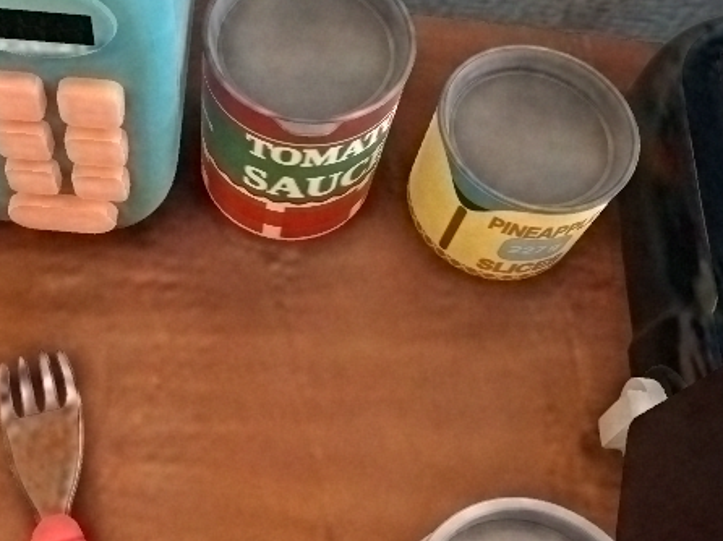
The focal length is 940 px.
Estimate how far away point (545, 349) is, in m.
0.326
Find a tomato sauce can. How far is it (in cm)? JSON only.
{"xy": [248, 162], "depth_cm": 30.2}
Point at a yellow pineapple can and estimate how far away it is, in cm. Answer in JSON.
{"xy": [488, 248], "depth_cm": 31.9}
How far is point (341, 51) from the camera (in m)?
0.295
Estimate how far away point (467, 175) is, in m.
0.296
